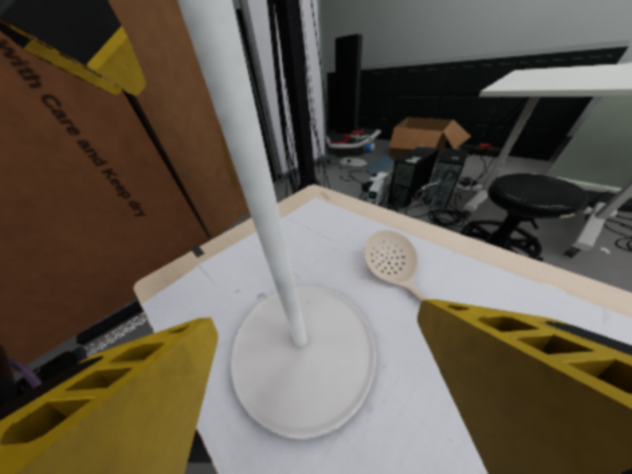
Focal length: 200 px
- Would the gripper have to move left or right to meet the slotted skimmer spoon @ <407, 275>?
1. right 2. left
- 1
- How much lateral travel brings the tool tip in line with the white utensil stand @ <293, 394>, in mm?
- left: 18 millimeters
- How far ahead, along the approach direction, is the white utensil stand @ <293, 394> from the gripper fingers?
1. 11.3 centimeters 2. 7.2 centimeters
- 2
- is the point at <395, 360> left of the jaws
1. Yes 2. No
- 2
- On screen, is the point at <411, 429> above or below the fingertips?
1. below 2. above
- 1
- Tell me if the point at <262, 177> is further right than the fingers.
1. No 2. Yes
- 1
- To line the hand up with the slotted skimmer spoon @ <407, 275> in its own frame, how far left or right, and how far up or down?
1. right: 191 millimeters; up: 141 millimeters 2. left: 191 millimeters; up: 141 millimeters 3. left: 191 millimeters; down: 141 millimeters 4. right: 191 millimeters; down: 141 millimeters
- 4
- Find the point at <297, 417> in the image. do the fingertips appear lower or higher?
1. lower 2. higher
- 2
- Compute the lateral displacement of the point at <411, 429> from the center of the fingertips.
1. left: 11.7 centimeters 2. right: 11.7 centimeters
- 2
